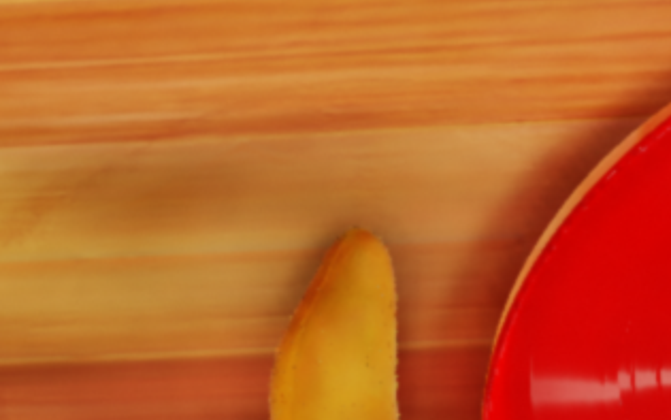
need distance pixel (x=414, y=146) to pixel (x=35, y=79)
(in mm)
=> 84 millimetres
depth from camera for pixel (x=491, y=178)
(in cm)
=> 14.9 centimetres
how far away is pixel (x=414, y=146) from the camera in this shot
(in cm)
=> 14.5 centimetres
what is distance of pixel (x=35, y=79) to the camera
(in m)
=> 0.137 metres
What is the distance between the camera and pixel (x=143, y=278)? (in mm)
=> 158 millimetres
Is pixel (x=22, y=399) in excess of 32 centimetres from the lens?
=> No
